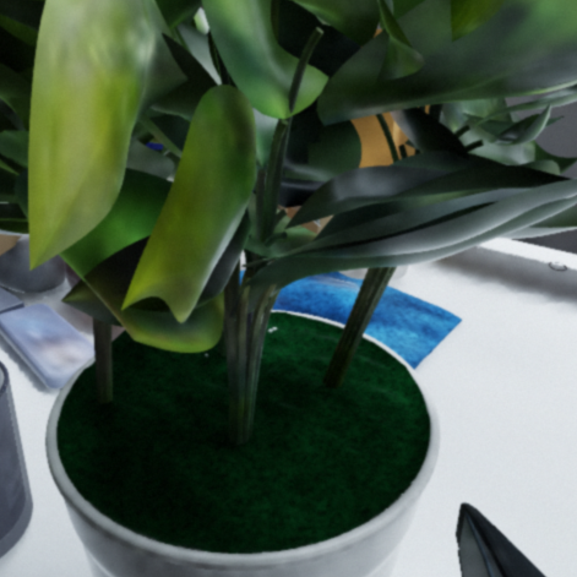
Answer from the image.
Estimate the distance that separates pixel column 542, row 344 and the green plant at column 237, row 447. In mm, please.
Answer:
I get 423 millimeters.
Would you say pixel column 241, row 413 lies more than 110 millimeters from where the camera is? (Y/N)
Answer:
Y
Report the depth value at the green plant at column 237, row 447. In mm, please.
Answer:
I'd say 213 millimeters.
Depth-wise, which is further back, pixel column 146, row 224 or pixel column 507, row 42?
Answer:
Pixel column 146, row 224, by depth.
